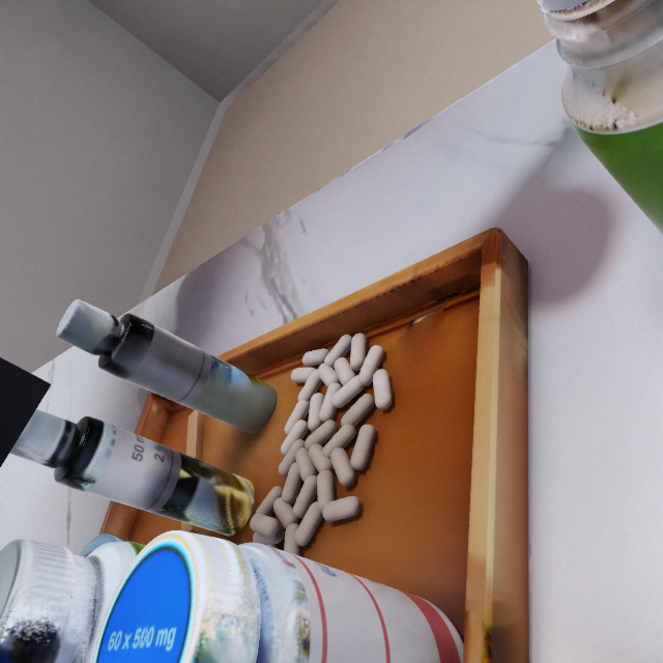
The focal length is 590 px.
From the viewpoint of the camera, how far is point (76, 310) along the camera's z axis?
256mm

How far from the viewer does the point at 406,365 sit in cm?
24.6

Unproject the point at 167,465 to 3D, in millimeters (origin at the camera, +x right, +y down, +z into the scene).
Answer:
(-72, 59, 259)

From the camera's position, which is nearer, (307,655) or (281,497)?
(307,655)

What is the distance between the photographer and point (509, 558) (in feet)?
0.54

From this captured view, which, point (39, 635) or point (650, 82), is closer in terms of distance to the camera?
point (650, 82)

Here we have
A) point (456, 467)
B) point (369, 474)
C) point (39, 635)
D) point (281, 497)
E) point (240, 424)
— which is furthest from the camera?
point (240, 424)

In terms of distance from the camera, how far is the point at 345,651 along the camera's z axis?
0.443 feet

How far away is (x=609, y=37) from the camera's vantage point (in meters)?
0.12

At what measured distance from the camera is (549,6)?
13.1cm

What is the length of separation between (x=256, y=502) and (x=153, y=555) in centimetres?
14.2

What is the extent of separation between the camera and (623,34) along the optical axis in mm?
116

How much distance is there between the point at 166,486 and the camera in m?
0.26

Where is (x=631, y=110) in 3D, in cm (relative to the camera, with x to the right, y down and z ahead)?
(6.3, -4.6, 12.4)

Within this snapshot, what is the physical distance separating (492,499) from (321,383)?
0.13m

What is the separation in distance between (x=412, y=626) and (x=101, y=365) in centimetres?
18.1

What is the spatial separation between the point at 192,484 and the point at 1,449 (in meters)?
0.11
